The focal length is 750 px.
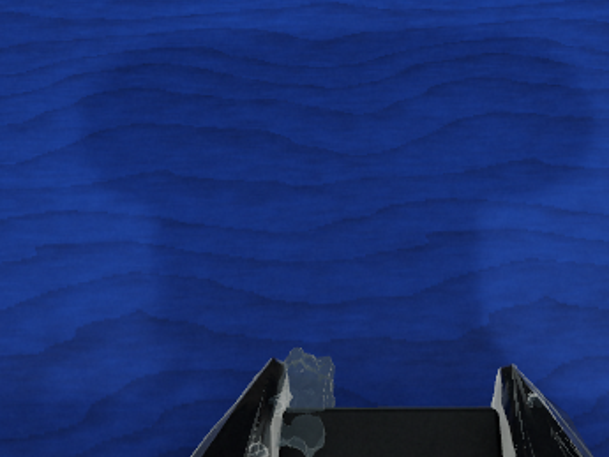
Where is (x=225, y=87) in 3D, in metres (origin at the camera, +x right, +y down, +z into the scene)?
(-0.014, -0.026, 0.140)

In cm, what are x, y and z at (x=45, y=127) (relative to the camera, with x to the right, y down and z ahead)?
(-4.6, -1.8, 13.9)

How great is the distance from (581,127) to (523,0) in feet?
0.103

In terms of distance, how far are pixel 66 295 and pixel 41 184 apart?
0.022 m

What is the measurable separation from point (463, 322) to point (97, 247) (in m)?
0.060

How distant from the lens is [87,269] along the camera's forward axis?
0.125m

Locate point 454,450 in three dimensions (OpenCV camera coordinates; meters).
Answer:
(0.017, 0.025, 0.084)

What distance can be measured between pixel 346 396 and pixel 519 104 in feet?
0.200

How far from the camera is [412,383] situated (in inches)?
4.34

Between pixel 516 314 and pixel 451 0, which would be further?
pixel 451 0

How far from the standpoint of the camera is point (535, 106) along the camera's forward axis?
0.131 meters

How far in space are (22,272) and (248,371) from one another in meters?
0.041

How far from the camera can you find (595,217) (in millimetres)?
120

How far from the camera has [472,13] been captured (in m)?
0.143

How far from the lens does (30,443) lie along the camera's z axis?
0.368 feet

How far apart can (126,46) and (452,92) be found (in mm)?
63

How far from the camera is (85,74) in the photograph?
5.67 inches

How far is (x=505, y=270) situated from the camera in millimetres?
117

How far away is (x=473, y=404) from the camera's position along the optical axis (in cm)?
10.8
